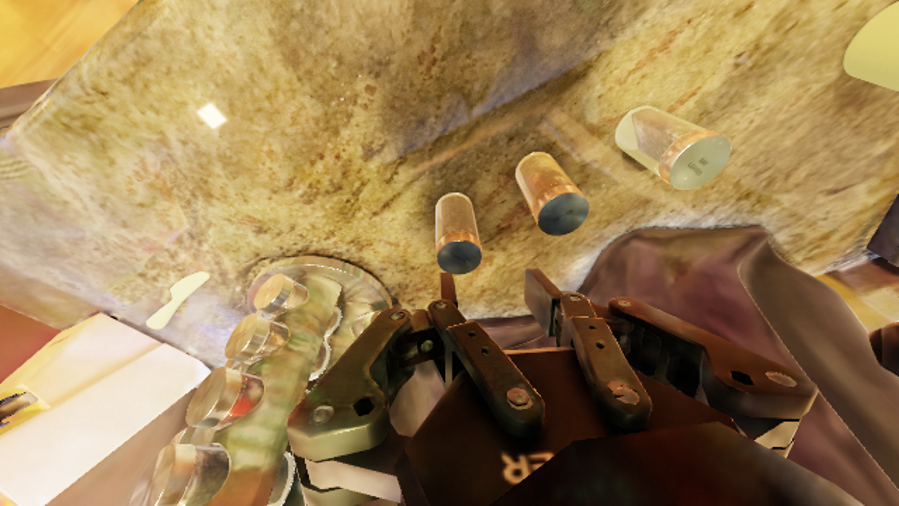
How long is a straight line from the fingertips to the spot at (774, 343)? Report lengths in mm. Measured at the fingertips, my distance to the spot at (774, 343) is 371 millimetres.
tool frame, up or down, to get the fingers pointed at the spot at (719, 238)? To aim directly at the spot at (719, 238), the end effector must shift, in its own frame, down.
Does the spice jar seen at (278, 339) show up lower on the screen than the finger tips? Yes.
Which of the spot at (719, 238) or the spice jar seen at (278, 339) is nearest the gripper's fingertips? Of the two candidates, the spot at (719, 238) and the spice jar seen at (278, 339), the one nearest the TCP is the spice jar seen at (278, 339).
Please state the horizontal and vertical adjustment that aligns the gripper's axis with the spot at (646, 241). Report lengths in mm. The alignment correction needed for the spot at (646, 241) in the end effector's frame is 241 millimetres to the right and 31 millimetres down.
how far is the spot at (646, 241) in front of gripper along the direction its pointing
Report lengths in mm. Ignoring sideways offset, the spot at (646, 241) is ahead of the fingertips along the gripper's pointing direction by 182 millimetres.
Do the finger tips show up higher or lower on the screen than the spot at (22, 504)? The finger tips are higher in the camera image.
